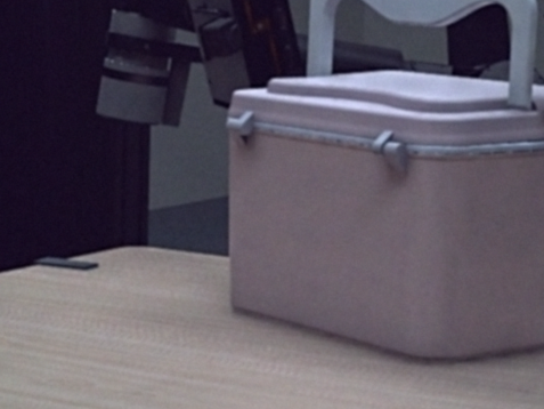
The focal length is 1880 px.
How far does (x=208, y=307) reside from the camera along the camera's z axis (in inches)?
49.35

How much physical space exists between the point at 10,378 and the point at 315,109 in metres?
0.26

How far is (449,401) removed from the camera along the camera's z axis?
1.01 m

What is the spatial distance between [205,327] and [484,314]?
18.4 cm

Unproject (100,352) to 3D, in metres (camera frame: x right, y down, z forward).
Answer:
(-0.101, 0.087, 1.108)

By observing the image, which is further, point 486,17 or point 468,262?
point 486,17

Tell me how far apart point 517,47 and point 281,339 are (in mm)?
229

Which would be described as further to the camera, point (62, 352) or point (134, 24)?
point (134, 24)

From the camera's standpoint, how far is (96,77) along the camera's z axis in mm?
2441

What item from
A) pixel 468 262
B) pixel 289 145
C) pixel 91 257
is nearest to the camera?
pixel 468 262

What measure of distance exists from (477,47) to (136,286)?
0.52 meters

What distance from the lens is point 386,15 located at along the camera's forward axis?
121.1 cm

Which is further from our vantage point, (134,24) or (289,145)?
(134,24)

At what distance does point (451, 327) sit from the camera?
1101 millimetres

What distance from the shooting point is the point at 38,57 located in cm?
285.1

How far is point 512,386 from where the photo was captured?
3.450 ft

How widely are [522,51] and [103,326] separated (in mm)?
312

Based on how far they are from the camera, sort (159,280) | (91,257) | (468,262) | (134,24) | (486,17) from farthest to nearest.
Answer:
1. (486,17)
2. (134,24)
3. (91,257)
4. (159,280)
5. (468,262)

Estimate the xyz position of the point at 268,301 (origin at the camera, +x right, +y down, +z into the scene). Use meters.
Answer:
(-0.002, 0.062, 1.212)

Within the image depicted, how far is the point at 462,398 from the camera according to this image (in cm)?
102.1

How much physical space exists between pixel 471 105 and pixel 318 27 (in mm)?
185

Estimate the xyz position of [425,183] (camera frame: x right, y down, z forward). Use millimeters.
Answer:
(89, -12, 1088)

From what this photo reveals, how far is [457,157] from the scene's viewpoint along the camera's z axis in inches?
42.66
